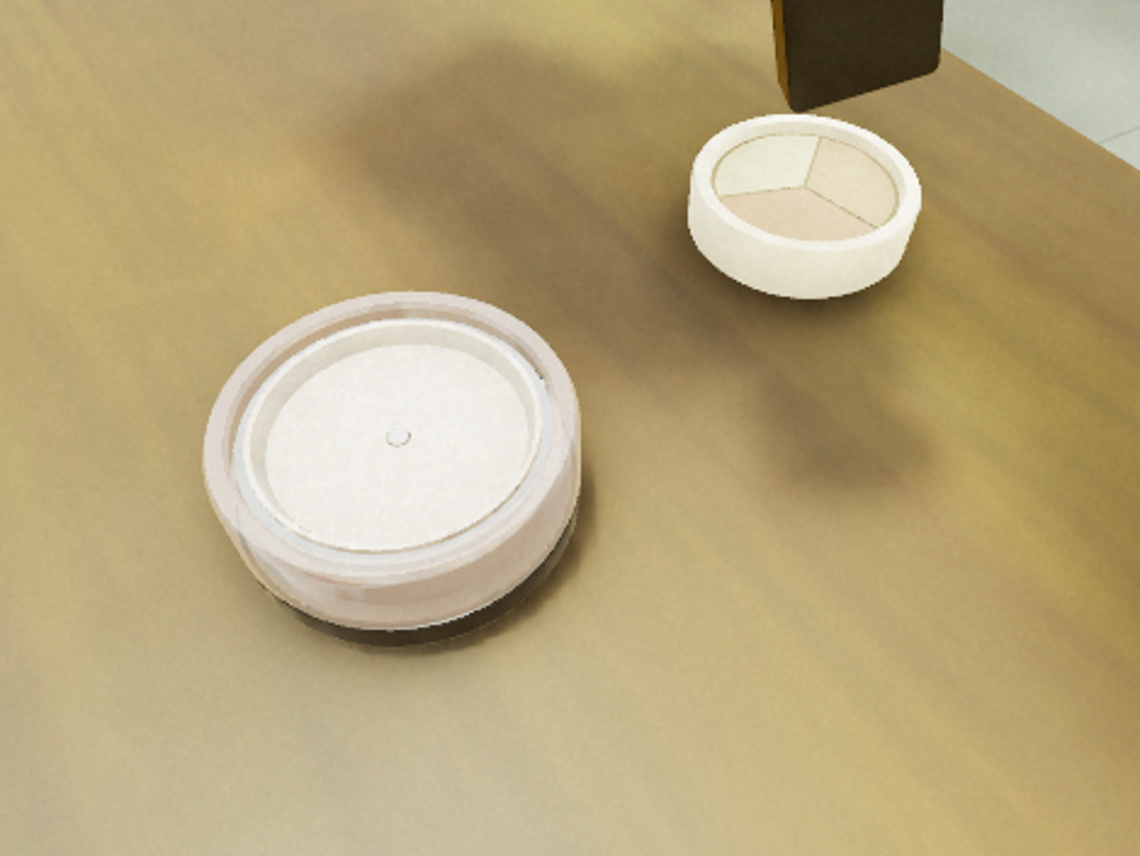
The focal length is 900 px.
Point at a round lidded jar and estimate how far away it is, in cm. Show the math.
Pixel: (433, 504)
Endpoints: (201, 469), (580, 469)
Size in the image = 580 − 201 = 379 px
Physical size ≈ 5.7 cm
Distance from the camera = focal length × physical size / size in the image = 900 × 5.7 / 379 = 13.5 cm
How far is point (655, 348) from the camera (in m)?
0.182
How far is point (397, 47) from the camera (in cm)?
25.1
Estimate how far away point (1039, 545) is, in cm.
15.5
